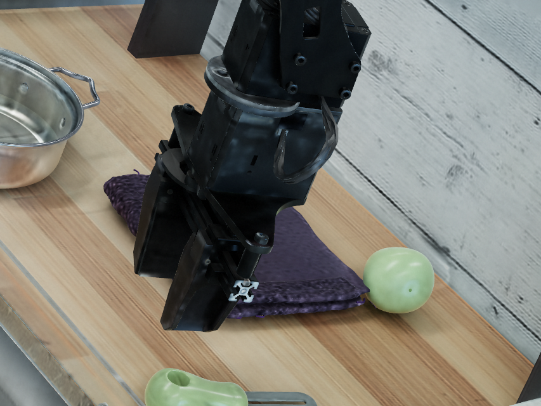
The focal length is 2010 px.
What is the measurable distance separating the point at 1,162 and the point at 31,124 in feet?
0.244

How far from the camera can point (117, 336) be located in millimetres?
889

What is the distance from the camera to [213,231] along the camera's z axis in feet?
2.601

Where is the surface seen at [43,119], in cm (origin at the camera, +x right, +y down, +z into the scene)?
(-11.5, -4.2, 101.5)

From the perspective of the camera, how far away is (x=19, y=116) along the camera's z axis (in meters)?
1.021

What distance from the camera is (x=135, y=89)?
109.2 cm

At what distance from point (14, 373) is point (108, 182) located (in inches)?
4.30

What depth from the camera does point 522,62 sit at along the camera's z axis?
0.969 metres

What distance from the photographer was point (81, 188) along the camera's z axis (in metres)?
0.986

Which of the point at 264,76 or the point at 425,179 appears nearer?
the point at 264,76

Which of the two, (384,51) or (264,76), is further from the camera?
(384,51)

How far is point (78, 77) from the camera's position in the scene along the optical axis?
1.023m

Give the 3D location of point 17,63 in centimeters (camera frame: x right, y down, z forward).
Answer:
(-12.8, -7.0, 101.5)

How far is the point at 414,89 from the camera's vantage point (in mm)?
1026

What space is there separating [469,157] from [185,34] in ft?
0.698

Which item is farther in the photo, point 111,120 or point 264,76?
point 111,120

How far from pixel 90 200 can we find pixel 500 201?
0.201 m
